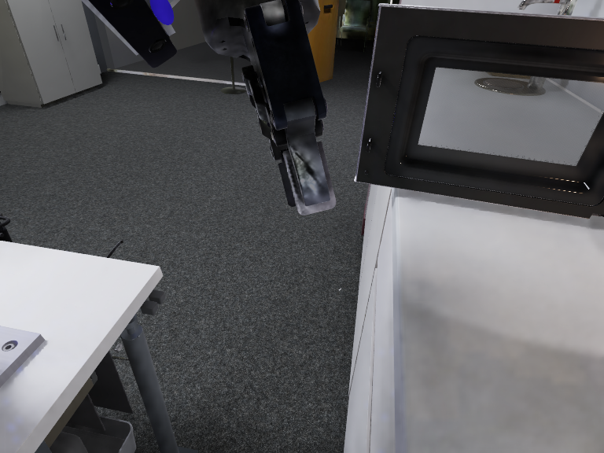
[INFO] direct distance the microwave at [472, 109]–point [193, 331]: 129.5 centimetres.
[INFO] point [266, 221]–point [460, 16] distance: 174.6 centimetres.
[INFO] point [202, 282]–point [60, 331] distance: 117.1 centimetres.
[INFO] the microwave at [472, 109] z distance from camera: 48.9 centimetres.
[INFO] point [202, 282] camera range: 167.4 centimetres.
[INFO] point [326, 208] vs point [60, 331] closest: Point [326, 208].
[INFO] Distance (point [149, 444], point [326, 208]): 121.1 centimetres.
